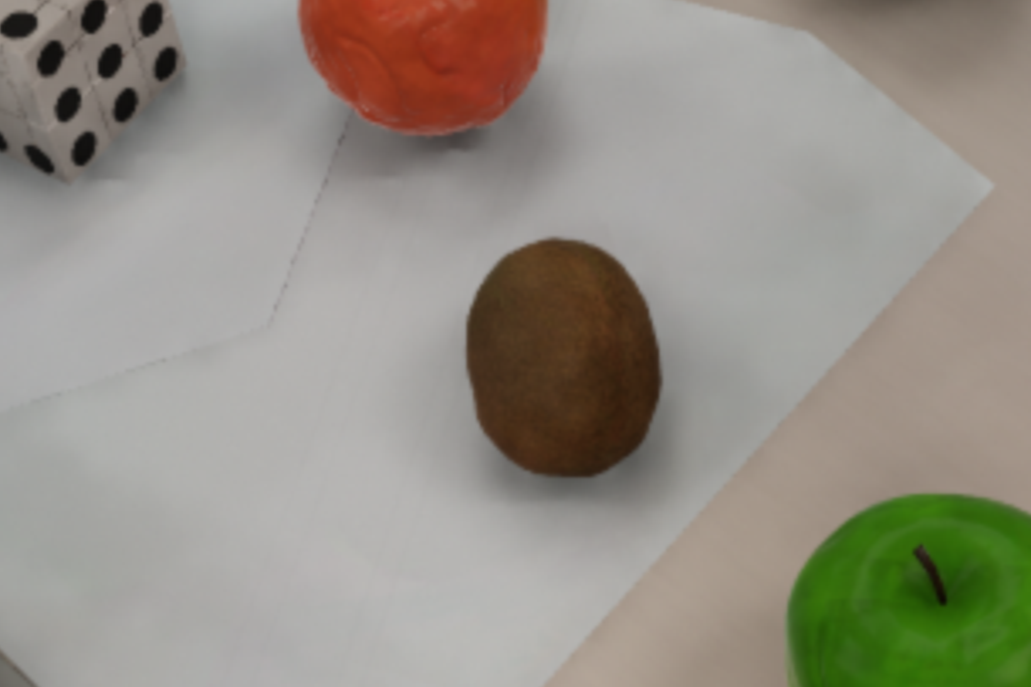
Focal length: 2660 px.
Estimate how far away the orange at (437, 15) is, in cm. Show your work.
Actual size ≈ 7.6 cm
Edges: (298, 15), (547, 15)
Size in pixels = 547 - 298 = 249 px
Depth = focal length · actual size / size in pixels = 2660 · 7.6 / 249 = 81.2 cm
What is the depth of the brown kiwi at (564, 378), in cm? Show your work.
Actual size ≈ 6.7 cm
Edges: (564, 240), (564, 476)
Size in pixels = 476 - 240 = 236 px
Depth = focal length · actual size / size in pixels = 2660 · 6.7 / 236 = 75.5 cm
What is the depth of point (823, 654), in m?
0.65
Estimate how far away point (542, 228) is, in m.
0.82
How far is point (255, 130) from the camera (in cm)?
85.3
